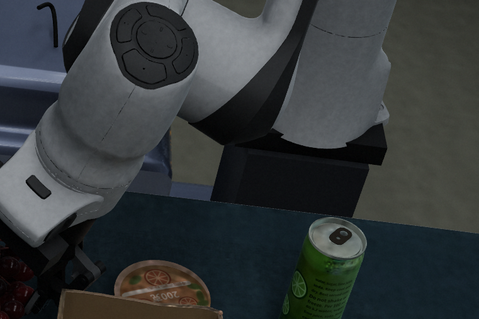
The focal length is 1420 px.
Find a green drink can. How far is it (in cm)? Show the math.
Pixel: (330, 245)
Edge pixels: (290, 280), (347, 299)
Size in the image = √((347 - 290)² + (299 - 280)²) = 60 px
Real size ≈ 5.5 cm
Depth = focal length · real size / size in the image = 1420 · 5.5 / 60 = 130.2 cm
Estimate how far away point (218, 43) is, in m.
1.107
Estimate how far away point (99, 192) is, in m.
1.108
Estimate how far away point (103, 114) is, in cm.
103.9
